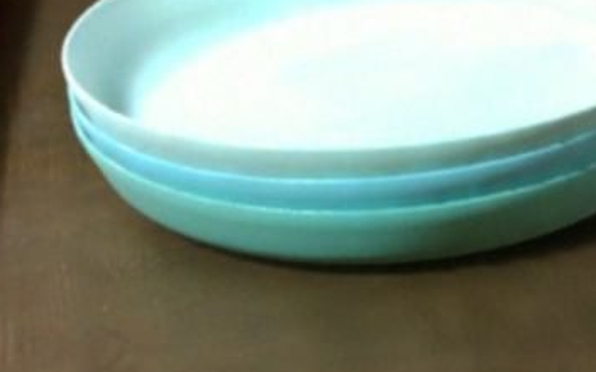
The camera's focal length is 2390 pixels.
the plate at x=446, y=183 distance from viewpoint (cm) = 60.6
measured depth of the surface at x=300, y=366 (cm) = 59.1
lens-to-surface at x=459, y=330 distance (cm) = 59.9
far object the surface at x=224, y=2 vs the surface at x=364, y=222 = surface at x=224, y=2
